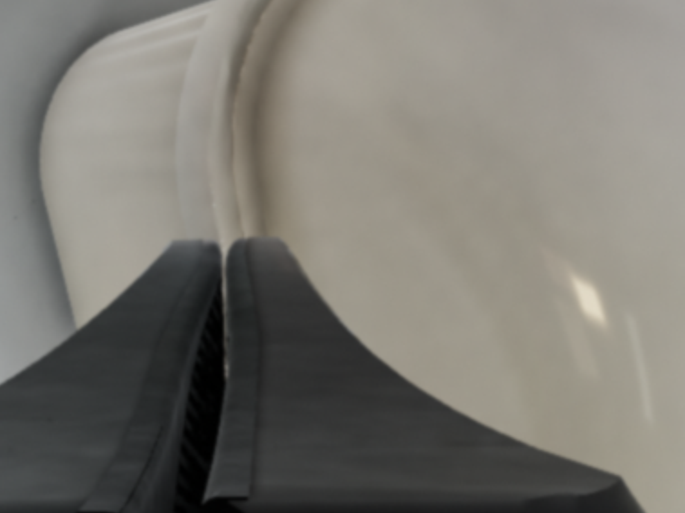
Need to know the nearer one: the surface at (684,233) or the surface at (91,100).
the surface at (684,233)

Need to know the nearer one: the surface at (423,365) or the surface at (60,42).
the surface at (423,365)

Need to know the nearer one: the surface at (20,8) or the surface at (649,418).
the surface at (649,418)

Measure how far the surface at (60,42) and the surface at (391,246) are from each other.
19.0 cm

Please tell me the depth of the surface at (391,246) as seen from the camera.
21.6 cm

